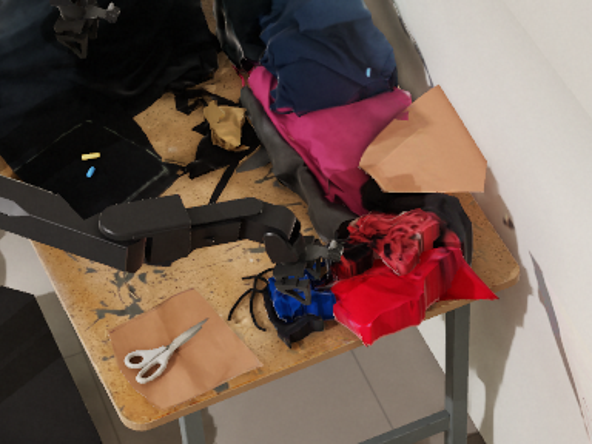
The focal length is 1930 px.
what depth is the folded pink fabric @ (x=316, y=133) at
approximately 405cm

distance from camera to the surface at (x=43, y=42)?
approximately 437cm

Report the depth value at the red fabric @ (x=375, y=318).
approximately 376cm

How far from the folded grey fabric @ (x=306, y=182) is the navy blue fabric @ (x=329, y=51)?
approximately 29cm

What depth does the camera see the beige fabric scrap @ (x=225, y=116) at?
approximately 418cm

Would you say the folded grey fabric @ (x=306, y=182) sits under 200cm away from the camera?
no

